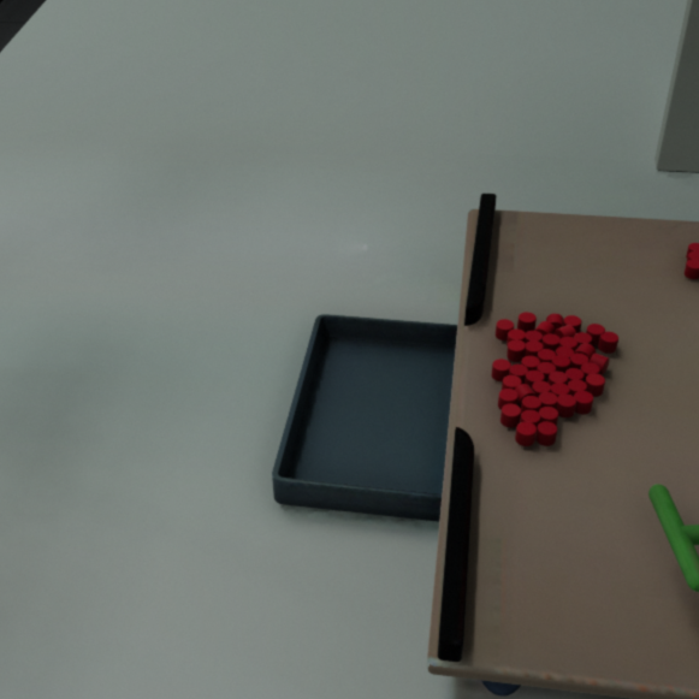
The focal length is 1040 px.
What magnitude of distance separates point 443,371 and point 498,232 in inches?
2.76

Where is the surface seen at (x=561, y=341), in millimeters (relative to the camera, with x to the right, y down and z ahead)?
(69, -3, 345)

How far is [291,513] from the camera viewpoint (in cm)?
31.8

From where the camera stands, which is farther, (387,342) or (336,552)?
(387,342)

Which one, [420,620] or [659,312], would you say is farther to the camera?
[659,312]

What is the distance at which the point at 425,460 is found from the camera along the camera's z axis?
0.333m

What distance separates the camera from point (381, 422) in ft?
1.137

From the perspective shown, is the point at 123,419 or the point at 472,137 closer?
the point at 123,419

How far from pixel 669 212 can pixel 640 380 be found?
13.6 cm

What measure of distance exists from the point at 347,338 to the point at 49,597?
14.2cm

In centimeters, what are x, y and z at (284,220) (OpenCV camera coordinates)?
(-2.8, -5.5, 44.7)

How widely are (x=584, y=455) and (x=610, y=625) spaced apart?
0.061 m

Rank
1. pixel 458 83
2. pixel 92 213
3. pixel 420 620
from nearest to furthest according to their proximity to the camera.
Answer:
1. pixel 420 620
2. pixel 92 213
3. pixel 458 83

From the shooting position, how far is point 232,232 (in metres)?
0.440

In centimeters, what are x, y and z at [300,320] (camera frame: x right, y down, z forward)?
(-1.9, -1.1, 39.3)

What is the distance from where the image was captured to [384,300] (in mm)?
402

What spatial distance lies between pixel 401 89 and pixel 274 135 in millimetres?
78

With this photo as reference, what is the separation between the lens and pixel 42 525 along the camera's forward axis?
0.315 meters

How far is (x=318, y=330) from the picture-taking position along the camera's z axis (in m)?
0.371

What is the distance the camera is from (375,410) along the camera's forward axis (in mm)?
351

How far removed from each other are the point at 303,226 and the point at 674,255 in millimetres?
150

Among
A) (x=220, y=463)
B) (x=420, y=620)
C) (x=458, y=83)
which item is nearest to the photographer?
(x=420, y=620)

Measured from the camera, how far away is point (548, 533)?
288 mm
